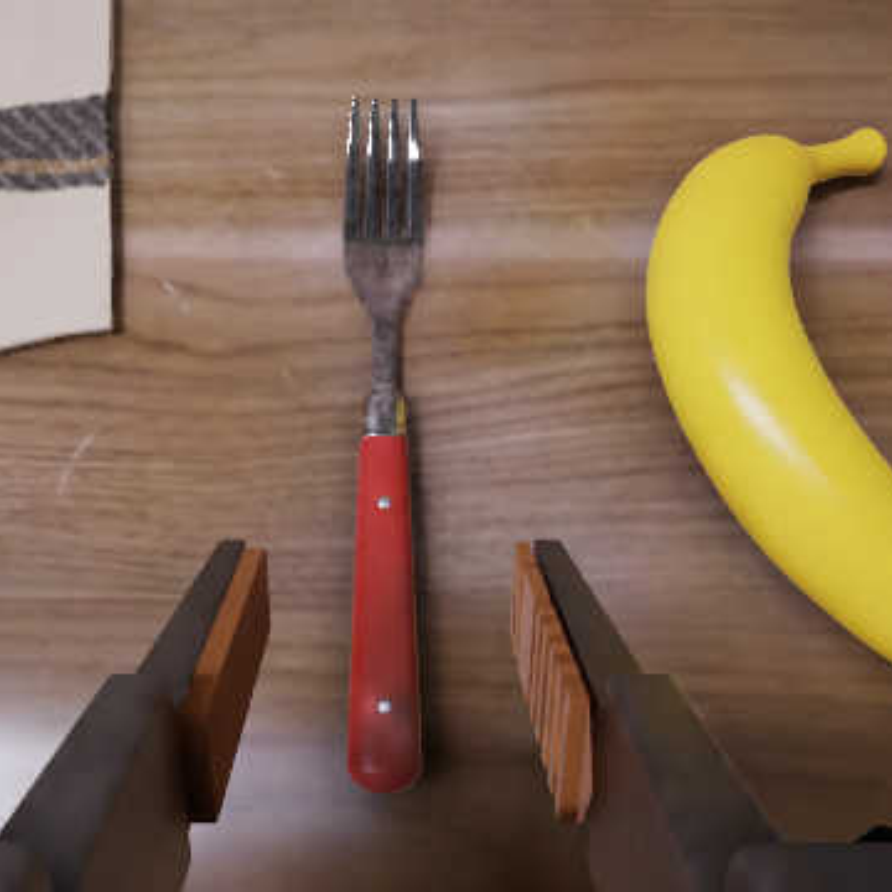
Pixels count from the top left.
Which way, and how far, should the hand shift sideways to be centered on the yellow toy banana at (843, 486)? 0.104 meters to the right
fingers to the red-handled fork how far 0.072 meters
For the fingers to point straight at the point at (737, 335), how much horizontal and vertical travel is needed? 0.085 meters to the right and 0.023 meters up
do i go right to grab the point at (177, 563)? True or false? false
What's the move from fingertips to the point at (761, 209), per gripper axis? 0.099 meters to the right, 0.052 meters up and 0.108 meters forward
How far does the hand need to go straight ahead to be even with the yellow toy banana? 0.060 meters
By how much should the gripper move forward to bring its tips level with the point at (177, 563)? 0.078 meters
